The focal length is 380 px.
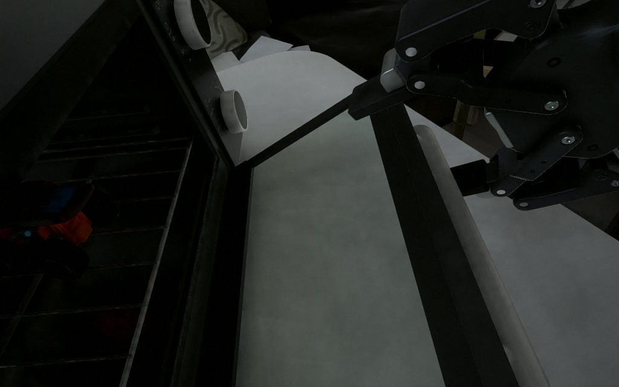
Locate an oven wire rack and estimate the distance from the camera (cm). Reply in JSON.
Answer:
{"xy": [123, 382], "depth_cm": 18.1}

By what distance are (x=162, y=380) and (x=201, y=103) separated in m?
0.209

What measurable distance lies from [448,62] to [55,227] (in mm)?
232

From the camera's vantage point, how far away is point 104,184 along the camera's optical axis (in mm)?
352

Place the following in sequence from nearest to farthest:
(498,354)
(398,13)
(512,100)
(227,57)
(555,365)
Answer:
(498,354), (512,100), (555,365), (227,57), (398,13)

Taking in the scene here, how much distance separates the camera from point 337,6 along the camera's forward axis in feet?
5.293

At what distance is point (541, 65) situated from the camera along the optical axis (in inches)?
6.13

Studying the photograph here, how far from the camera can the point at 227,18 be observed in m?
1.348

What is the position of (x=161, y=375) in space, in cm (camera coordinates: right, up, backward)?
(-8.7, -10.7, -22.1)

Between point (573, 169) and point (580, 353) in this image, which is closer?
point (573, 169)

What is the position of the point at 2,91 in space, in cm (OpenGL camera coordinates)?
(-11.8, 3.9, -14.6)

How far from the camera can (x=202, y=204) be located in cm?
32.5

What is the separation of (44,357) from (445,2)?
30.0 cm

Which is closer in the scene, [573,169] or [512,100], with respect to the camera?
[512,100]

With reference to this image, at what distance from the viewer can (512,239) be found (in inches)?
12.51

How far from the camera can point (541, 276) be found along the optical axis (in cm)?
29.2

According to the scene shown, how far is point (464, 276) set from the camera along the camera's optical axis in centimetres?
16.8

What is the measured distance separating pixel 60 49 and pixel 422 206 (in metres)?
0.191
